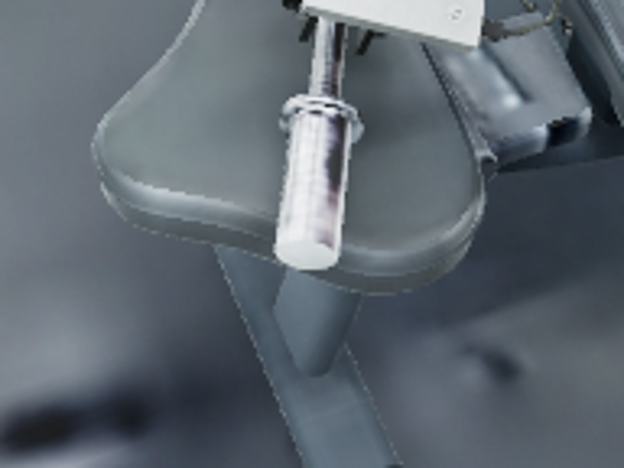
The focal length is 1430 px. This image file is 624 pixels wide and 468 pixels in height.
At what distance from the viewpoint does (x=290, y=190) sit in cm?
114.5

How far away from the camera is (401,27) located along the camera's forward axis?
103.1 cm

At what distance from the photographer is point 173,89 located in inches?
49.77

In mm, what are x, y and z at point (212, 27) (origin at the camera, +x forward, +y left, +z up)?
(1299, 90, 187)

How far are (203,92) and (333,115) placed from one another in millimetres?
145

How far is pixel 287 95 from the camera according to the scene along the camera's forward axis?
49.58 inches

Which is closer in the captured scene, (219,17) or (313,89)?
(313,89)

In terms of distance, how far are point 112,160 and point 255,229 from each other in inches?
5.40

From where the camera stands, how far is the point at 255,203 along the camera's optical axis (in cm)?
120.4

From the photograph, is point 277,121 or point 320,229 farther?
point 277,121

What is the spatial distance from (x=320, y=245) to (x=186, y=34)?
0.285 m

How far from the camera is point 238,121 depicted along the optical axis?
4.087ft

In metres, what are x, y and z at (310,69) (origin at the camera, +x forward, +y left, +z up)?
(1.273, 0.002, 0.146)

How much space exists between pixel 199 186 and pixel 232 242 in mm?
60

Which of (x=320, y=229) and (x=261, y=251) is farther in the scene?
(x=261, y=251)

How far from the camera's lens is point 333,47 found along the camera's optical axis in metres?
1.225

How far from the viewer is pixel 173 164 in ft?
4.016
